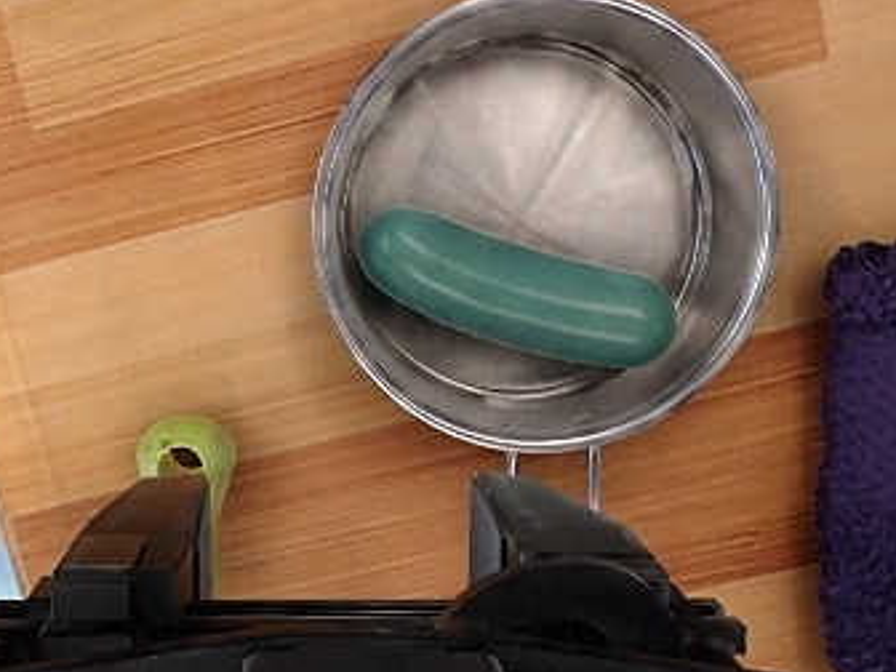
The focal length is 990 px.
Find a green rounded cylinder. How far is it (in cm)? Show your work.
Location: (542, 318)
Edge pixels: (357, 245), (671, 339)
Span in the image = √((671 − 357)² + (339 − 245)²) = 328 px
Actual span ≈ 7.2 cm
Depth = focal length × actual span ÷ span in the image = 990 × 7.2 ÷ 328 = 21.7 cm
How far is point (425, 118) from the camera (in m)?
0.236
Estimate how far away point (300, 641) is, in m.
0.109
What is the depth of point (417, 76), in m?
0.234
